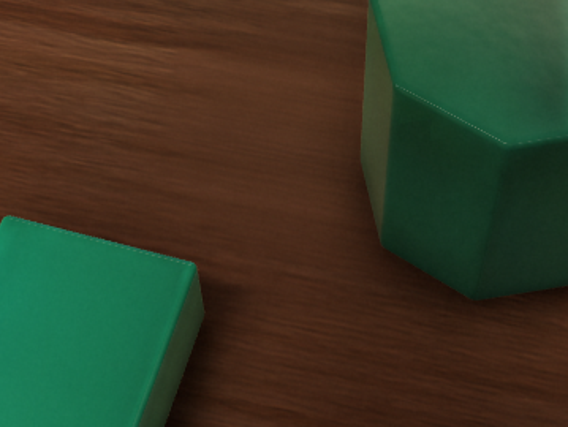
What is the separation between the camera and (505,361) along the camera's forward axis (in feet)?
0.610

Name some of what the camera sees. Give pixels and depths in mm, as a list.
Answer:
- green block (543, 43): 164 mm

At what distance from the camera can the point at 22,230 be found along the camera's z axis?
0.180 metres

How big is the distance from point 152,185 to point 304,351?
0.117 feet

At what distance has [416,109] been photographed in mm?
161

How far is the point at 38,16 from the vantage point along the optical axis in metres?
0.219

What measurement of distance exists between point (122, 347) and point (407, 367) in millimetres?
41

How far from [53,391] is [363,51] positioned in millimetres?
79

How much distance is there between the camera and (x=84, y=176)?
7.98 inches

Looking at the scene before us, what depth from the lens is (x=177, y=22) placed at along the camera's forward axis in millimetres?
218

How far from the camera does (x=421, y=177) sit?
173 mm

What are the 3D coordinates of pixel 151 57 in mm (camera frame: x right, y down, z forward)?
(-21, -25, 214)

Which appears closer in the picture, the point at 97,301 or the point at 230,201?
the point at 97,301

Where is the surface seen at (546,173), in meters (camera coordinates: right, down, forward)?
(0.032, -0.005, 0.162)

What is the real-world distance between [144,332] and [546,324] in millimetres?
58

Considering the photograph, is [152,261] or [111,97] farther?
[111,97]

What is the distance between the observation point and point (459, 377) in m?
0.185
